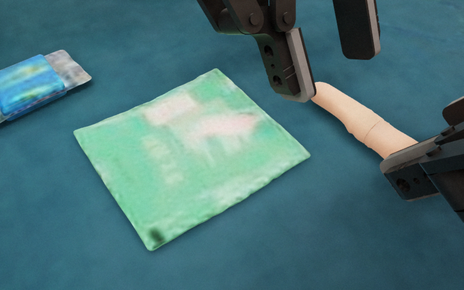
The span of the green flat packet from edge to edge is 9.7 centimetres.
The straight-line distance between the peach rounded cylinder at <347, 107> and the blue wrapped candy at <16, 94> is 18.8 centimetres.
